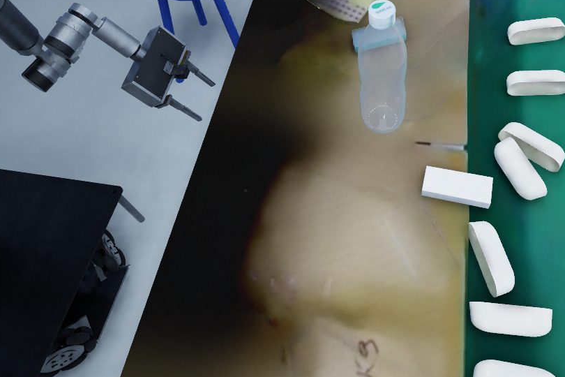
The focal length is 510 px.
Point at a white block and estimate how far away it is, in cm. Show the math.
Location: (450, 189)
Endpoints: (424, 180), (491, 193)
Apparent span = sqrt((491 - 424)^2 + (193 - 180)^2) = 68 px
Actual span ≈ 10.4 cm
Distance from the camera = focal length * actual span / apparent span = 510 * 10.4 / 68 = 78.0 cm
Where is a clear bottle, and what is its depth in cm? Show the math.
Location: (388, 98)
Endpoints: (359, 78), (405, 78)
Apparent span = 405 - 359 = 46 px
Actual span ≈ 6.8 cm
Distance from the camera = focal length * actual span / apparent span = 510 * 6.8 / 46 = 75.4 cm
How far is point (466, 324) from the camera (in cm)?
69.8
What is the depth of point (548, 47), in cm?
98.9
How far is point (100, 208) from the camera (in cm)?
130.5
